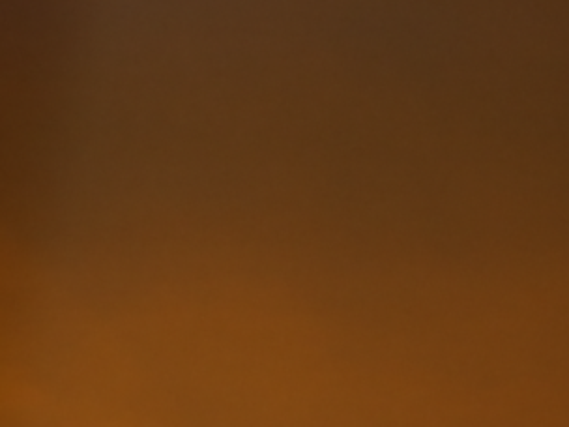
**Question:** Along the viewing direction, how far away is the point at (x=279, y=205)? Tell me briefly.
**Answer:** 0.859 metres from the camera.

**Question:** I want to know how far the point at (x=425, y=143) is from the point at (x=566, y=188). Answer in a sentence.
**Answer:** It comes to 0.024 metres.

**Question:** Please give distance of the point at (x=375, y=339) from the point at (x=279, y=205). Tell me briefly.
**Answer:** 0.027 metres or so.

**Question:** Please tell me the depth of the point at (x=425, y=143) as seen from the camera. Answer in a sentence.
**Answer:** I'd say 0.858 metres.

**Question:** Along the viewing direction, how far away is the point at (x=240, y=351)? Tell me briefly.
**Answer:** 0.863 metres, roughly.

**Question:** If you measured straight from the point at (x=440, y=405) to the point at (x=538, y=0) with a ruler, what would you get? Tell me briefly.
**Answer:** approx 0.068 metres

